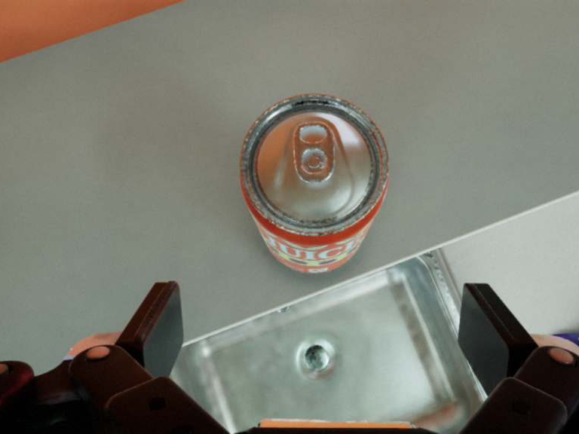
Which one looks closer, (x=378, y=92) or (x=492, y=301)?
(x=492, y=301)

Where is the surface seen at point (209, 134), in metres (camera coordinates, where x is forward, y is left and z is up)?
(0.298, 0.047, 0.048)

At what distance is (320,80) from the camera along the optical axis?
30.3 centimetres

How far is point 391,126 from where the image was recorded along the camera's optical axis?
294 millimetres

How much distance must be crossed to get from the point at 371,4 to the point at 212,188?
0.150m

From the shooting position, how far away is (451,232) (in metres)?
0.279

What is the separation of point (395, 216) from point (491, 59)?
0.375 feet

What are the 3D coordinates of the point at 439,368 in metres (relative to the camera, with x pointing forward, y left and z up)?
(0.851, -0.252, -0.256)

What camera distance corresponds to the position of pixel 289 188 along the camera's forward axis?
0.598 ft

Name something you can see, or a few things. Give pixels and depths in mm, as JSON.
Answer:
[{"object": "red can", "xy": [332, 199], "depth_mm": 181}]

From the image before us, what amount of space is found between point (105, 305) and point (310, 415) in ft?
2.150

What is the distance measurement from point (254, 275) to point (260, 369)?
633 millimetres

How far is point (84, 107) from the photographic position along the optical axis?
305 millimetres

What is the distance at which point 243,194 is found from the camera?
0.625 feet

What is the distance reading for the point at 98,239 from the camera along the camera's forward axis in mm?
286

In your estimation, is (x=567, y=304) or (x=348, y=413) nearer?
(x=567, y=304)

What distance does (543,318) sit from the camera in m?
0.762

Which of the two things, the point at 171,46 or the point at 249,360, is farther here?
the point at 249,360
